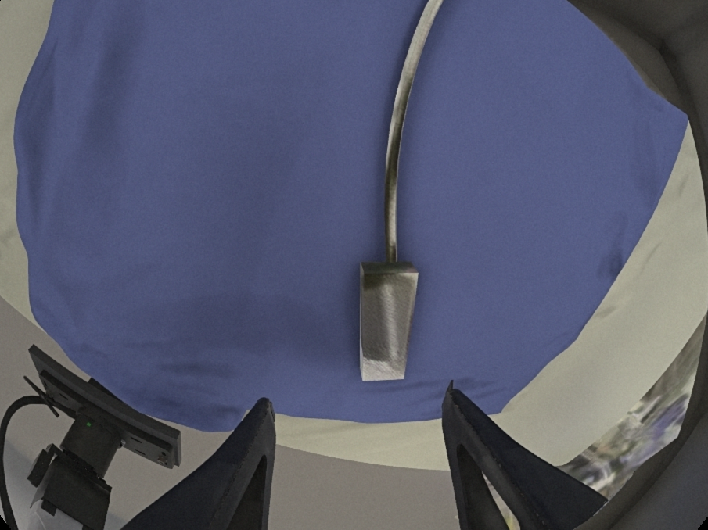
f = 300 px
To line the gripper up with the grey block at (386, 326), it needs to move 16 mm right.
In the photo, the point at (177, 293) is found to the left of the gripper.
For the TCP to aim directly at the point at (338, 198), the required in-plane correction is 7 mm left and 55 mm up.
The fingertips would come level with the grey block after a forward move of 53 mm.
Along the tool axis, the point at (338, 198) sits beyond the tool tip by 65 mm.
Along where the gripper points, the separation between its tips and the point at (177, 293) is 61 mm.
